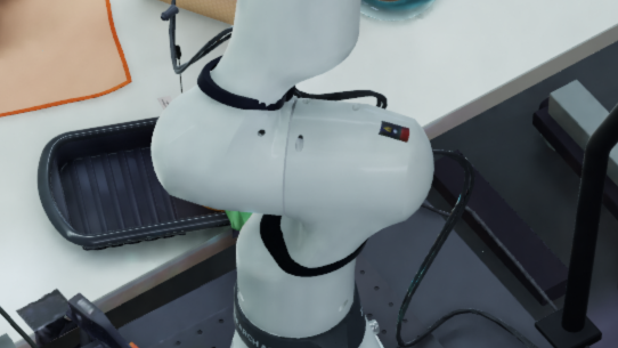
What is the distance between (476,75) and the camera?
4.300 meters

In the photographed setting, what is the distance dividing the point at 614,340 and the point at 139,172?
1.050 m

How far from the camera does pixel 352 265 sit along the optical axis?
3.808m

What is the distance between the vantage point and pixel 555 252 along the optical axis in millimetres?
5168

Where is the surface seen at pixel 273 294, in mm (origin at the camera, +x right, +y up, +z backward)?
(-33, -112, -3793)

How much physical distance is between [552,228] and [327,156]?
61.29 inches

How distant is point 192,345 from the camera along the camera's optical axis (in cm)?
406.6

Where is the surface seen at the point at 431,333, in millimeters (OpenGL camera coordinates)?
(122, -159, -4089)

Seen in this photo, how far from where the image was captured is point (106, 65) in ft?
14.127

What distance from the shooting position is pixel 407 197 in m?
3.678

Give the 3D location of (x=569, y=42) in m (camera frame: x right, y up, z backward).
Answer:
(0.275, 0.139, -4.331)

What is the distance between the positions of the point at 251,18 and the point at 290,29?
39mm

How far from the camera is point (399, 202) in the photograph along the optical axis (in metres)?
3.677

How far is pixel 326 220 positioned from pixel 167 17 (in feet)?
1.135

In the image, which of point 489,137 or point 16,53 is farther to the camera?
point 489,137

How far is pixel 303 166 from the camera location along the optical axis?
3669 millimetres

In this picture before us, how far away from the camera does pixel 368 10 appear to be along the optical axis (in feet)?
14.286

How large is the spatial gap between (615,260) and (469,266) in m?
1.037

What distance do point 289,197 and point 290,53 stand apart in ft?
0.477
